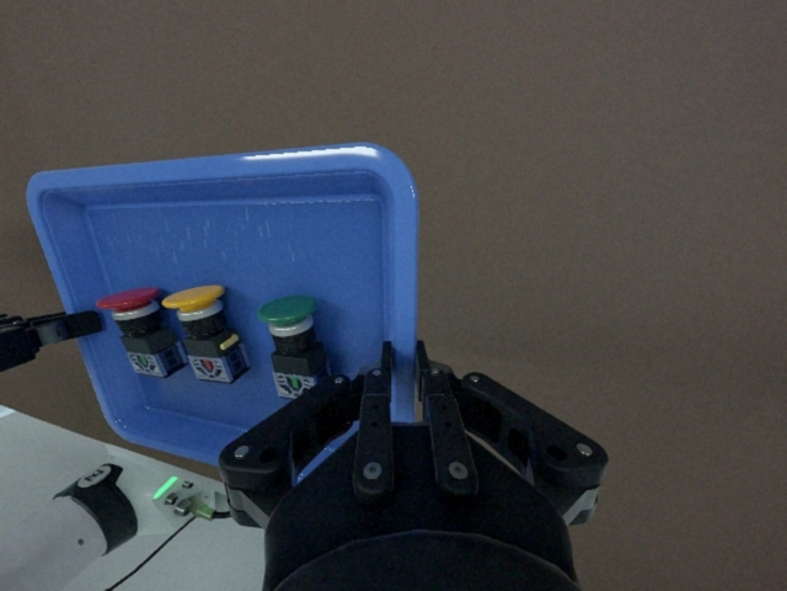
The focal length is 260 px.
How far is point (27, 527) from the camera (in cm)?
33.8
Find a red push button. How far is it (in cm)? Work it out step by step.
Position in the image: (146, 333)
Edge pixels: (125, 292), (173, 374)
Span in the image = √((173 − 125)² + (374 − 292)²) = 95 px
Actual span ≈ 8.1 cm
Depth = focal length × actual span / span in the image = 260 × 8.1 / 95 = 22.2 cm
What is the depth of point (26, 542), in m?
0.33
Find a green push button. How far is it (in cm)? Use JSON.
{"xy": [290, 378], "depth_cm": 19.2}
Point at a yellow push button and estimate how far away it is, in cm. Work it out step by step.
Position in the image: (214, 352)
Edge pixels: (190, 288), (223, 383)
Span in the image = √((223 − 190)² + (383 − 288)²) = 101 px
Actual span ≈ 8.2 cm
Depth = focal length × actual span / span in the image = 260 × 8.2 / 101 = 21.1 cm
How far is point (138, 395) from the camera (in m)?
0.28
